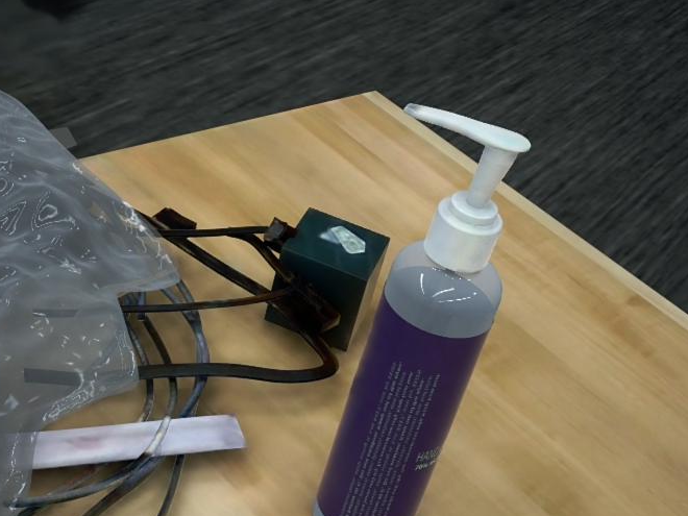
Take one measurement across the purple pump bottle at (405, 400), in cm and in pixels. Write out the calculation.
True span ≈ 4.6 cm
Edges: (352, 383), (454, 417)
Span in pixels = sqrt((454 - 352)^2 + (417 - 383)^2) = 108 px
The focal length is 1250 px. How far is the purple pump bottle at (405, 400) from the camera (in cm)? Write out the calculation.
Distance from the camera = focal length * true span / span in pixels = 1250 * 4.6 / 108 = 53.2 cm
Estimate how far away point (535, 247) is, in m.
0.826
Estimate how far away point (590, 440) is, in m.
0.677
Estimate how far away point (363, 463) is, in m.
0.540
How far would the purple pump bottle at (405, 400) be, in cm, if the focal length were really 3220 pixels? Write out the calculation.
Distance from the camera = focal length * true span / span in pixels = 3220 * 4.6 / 108 = 137.1 cm
